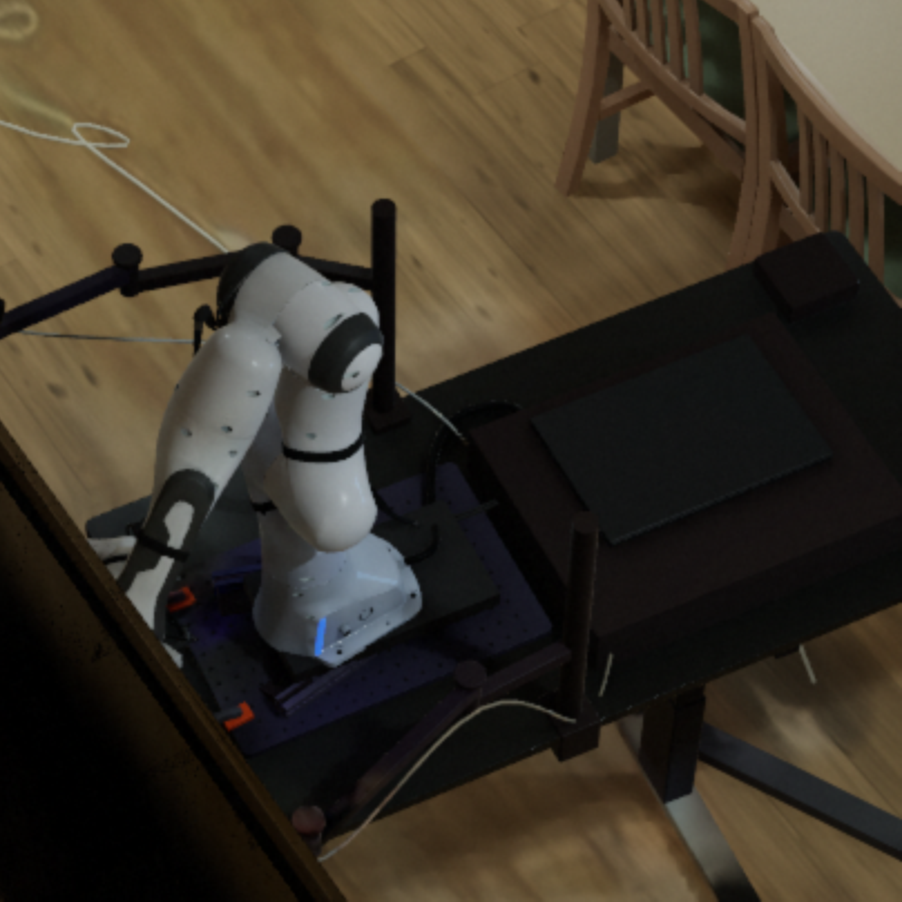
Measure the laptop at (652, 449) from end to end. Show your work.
Physical span ~ 34.4 cm
Opposite edges: (567, 484), (792, 394)
Span in the image = sqrt((792 - 567)**2 + (484 - 394)**2) = 242 px
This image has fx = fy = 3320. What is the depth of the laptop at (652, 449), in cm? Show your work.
Distance = focal length * physical span / span in the image = 3320 * 34.4 / 242 = 471.9 cm
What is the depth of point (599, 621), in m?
4.365
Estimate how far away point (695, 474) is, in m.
4.479
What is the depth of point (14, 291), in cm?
601.5
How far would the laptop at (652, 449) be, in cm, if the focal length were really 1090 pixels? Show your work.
Distance = focal length * physical span / span in the image = 1090 * 34.4 / 242 = 154.9 cm
